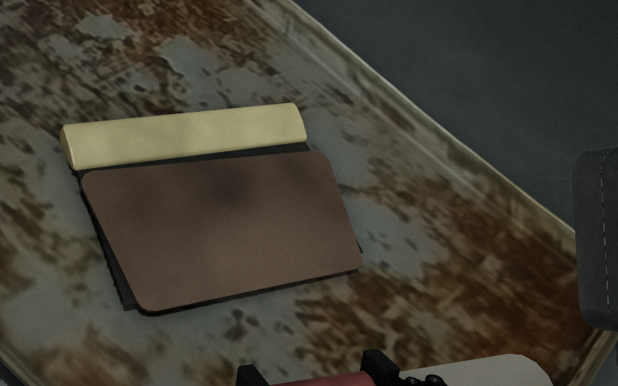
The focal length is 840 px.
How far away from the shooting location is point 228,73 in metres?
0.545

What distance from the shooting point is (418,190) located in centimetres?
54.4

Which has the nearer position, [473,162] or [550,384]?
[550,384]

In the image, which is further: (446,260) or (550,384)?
(446,260)

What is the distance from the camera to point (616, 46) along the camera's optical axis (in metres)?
0.750

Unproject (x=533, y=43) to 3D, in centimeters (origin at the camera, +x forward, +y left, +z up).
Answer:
(70.3, -18.9, 12.5)

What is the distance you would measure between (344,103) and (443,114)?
8.1cm

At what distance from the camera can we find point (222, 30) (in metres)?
0.567

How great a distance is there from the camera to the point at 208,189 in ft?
1.548

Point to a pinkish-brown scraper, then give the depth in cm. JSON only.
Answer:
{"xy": [202, 254], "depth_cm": 44.6}

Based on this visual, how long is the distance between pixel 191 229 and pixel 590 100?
0.385 metres

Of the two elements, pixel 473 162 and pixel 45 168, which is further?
pixel 473 162

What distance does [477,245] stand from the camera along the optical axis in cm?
53.1

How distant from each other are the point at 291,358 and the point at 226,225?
82mm

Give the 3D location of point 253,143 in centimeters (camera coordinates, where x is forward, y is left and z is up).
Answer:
(50.6, 3.3, 3.0)

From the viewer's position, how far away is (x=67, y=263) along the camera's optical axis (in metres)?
0.422

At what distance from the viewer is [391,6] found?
66.2cm

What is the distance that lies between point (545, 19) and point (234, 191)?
1.274ft
